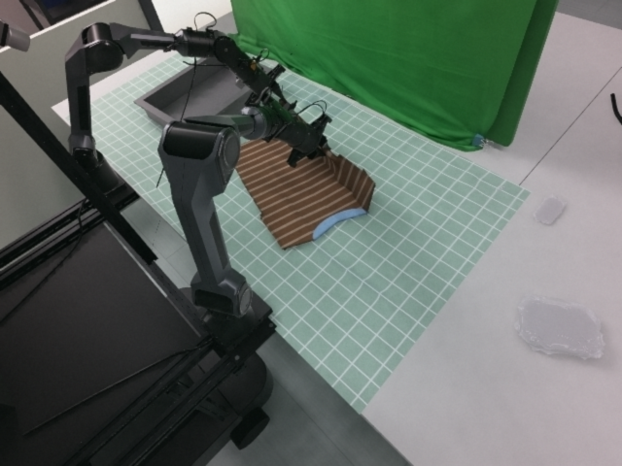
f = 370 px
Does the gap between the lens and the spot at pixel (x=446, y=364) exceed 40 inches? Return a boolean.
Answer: false
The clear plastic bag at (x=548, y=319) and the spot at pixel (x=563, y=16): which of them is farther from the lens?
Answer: the spot at pixel (x=563, y=16)
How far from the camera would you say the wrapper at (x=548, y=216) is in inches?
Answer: 34.5 inches
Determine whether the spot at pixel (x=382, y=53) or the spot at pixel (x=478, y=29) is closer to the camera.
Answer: the spot at pixel (x=478, y=29)
